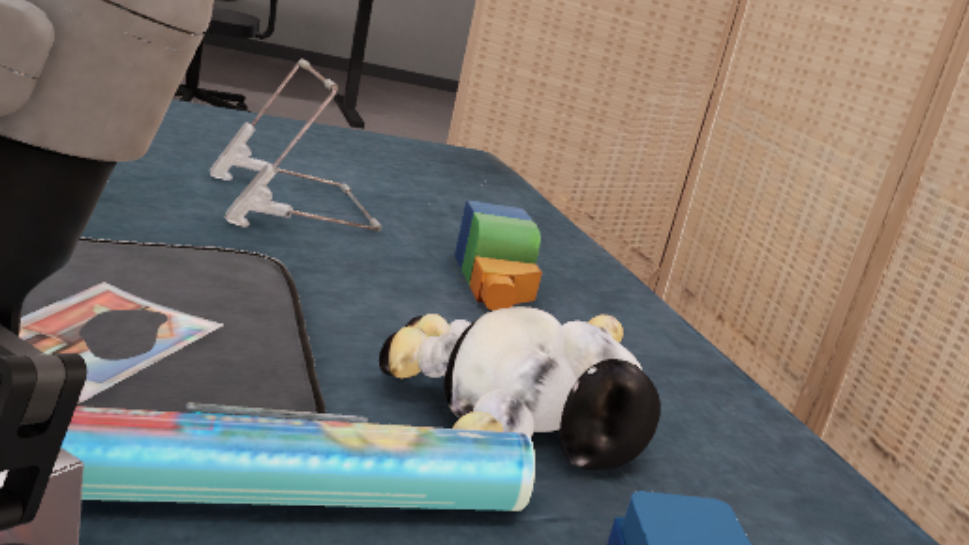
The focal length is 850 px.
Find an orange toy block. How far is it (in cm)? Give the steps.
Location: (492, 286)
Edges: (469, 281), (536, 289)
Span in the image = √((536 − 469)² + (289 − 281)²) = 67 px
Physical span ≈ 6.5 cm
Distance from the camera = focal length × physical span / span in the image = 850 × 6.5 / 67 = 82.5 cm
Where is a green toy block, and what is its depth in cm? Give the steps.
Location: (515, 235)
Edges: (465, 246), (536, 257)
Span in the image = √((536 − 465)² + (257 − 246)²) = 72 px
Physical span ≈ 7.0 cm
Distance from the camera = focal length × physical span / span in the image = 850 × 7.0 / 72 = 82.6 cm
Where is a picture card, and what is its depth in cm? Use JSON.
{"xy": [55, 322], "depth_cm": 55.2}
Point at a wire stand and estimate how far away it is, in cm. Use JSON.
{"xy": [248, 202], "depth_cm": 80.3}
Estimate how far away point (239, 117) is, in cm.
118.0
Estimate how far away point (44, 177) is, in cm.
25.0
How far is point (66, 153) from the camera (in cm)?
24.5
